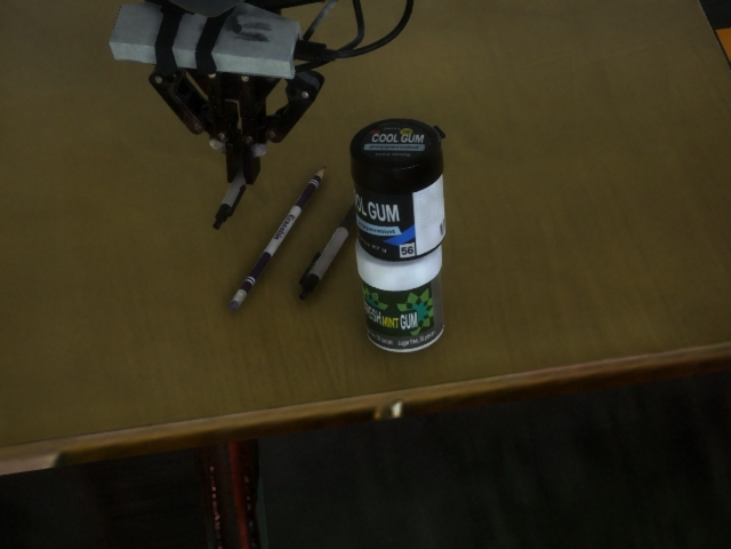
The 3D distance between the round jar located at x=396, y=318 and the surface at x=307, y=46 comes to 0.20 m.
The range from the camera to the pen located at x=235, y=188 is 2.17 m.
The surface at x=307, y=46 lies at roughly 2.01 m from the camera.
